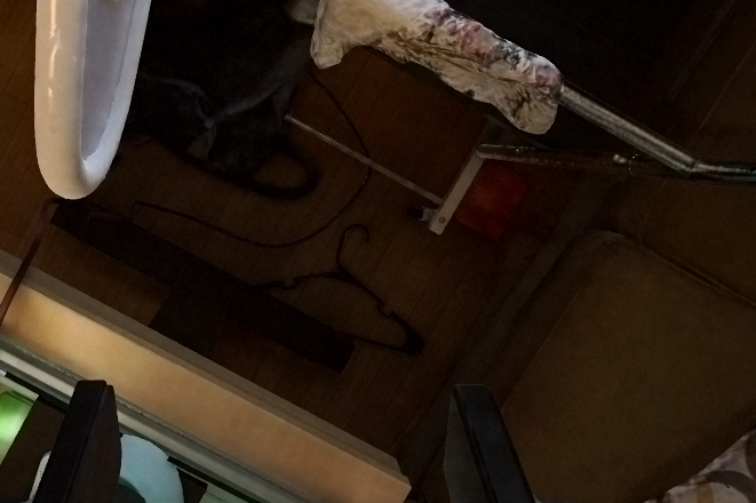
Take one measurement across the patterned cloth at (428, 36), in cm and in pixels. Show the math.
Physical size ≈ 25.0 cm
Edge pixels: (319, 3), (563, 78)
Size in the image = √((563 − 319)² + (78 − 3)²) = 255 px
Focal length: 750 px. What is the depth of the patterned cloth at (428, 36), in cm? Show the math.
Depth = focal length × physical size ÷ size in the image = 750 × 25.0 ÷ 255 = 73.5 cm
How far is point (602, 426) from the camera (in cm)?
116.6
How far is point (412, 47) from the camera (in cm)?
79.7
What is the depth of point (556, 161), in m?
1.042
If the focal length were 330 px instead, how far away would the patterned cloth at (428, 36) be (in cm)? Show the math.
Depth = focal length × physical size ÷ size in the image = 330 × 25.0 ÷ 255 = 32.4 cm
